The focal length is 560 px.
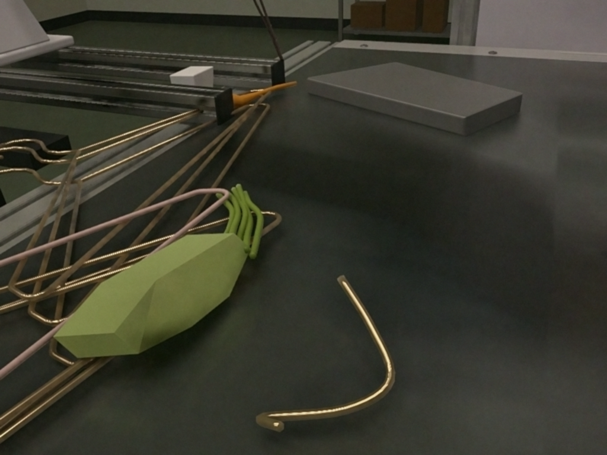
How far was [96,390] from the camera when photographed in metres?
0.26

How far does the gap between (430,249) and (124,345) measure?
191 mm

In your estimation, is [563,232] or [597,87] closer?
[563,232]

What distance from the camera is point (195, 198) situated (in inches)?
16.62

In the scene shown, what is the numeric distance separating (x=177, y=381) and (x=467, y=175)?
0.923ft

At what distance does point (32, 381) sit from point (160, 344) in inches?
2.34

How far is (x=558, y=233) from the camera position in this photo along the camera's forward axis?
0.36 meters

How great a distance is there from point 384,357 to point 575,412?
83mm

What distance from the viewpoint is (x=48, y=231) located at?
1.270 feet

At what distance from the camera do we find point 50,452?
22.8 cm

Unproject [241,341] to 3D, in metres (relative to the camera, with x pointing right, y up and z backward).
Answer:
(-0.031, -0.057, -0.282)

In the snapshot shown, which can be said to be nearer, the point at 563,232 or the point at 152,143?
the point at 563,232

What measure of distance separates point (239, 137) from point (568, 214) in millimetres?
292

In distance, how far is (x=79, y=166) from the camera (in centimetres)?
49.8

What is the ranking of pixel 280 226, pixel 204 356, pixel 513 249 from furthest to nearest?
1. pixel 280 226
2. pixel 513 249
3. pixel 204 356

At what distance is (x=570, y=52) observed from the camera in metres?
0.77

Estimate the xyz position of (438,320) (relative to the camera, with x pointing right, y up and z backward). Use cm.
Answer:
(7.0, -4.8, -29.0)

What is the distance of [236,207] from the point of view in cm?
37.0

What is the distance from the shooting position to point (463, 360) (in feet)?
0.87

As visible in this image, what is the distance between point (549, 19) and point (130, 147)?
0.59 meters

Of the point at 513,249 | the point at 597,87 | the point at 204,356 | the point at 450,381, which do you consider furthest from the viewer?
the point at 597,87

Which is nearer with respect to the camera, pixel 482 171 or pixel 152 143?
pixel 482 171

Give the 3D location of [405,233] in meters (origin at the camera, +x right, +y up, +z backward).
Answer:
(0.066, -0.004, -0.367)
